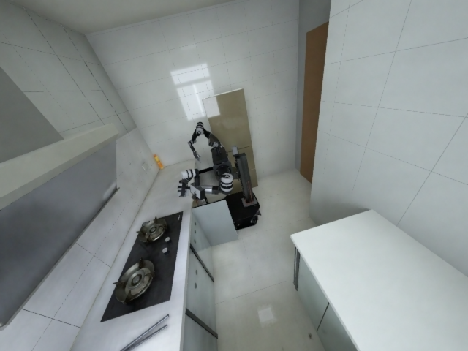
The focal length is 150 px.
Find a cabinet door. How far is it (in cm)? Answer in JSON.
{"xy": [216, 227], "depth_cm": 173.1}
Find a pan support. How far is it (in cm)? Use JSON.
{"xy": [121, 292], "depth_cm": 91.3}
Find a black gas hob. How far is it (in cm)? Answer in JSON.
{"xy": [160, 256], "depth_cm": 108.6}
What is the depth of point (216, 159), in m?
1.497
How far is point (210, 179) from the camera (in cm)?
230.0
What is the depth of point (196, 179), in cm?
108.1
